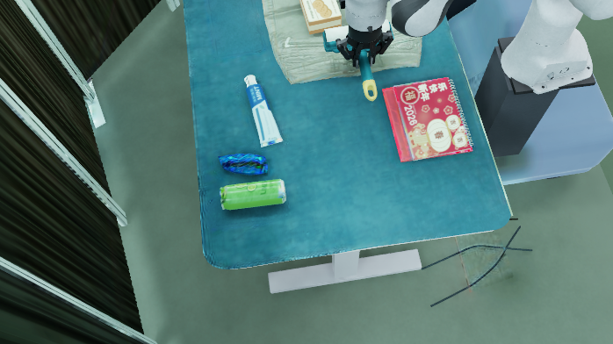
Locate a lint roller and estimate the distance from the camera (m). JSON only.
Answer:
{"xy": [366, 73], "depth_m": 1.346}

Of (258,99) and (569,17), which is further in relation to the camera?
(258,99)

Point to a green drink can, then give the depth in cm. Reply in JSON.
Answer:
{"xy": [243, 192], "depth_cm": 128.5}

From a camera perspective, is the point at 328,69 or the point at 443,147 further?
the point at 328,69

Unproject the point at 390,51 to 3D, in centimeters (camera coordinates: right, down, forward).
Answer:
(22.2, -32.0, 149.8)

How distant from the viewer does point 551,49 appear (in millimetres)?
1320

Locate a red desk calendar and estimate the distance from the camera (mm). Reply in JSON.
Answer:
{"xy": [425, 104], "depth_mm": 1417}

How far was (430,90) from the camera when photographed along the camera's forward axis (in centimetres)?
143.4

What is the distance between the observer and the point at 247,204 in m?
1.291

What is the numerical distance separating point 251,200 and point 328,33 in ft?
1.485

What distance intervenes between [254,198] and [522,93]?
0.728 metres

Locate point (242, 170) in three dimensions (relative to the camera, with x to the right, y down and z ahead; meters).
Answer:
(-0.153, -0.003, 1.353)

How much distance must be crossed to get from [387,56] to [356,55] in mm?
189

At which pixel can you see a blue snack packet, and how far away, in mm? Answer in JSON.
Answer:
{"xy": [250, 167], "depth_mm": 1353}

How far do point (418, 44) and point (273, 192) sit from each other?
581 millimetres

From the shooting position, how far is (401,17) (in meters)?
1.075

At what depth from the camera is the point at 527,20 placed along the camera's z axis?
51.60 inches

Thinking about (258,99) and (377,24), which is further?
(258,99)

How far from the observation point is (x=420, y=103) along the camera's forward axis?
4.658 ft

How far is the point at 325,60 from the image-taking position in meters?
1.497

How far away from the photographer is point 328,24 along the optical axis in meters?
1.514
